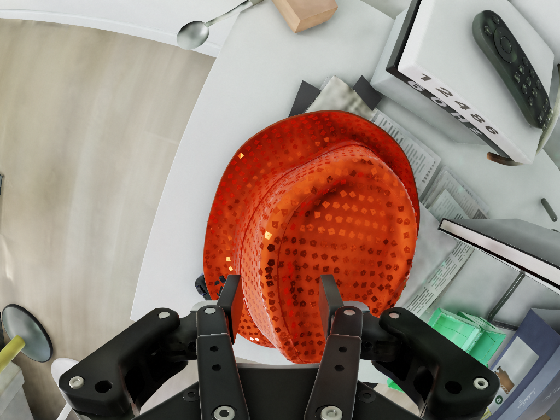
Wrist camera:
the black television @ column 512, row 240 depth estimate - 19.3 cm
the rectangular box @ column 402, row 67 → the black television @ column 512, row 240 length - 17.5 cm
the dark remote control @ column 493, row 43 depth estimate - 14.2 cm
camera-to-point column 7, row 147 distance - 74.6 cm
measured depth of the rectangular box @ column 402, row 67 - 17.1 cm
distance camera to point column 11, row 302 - 89.4 cm
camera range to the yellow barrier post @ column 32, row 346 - 89.8 cm
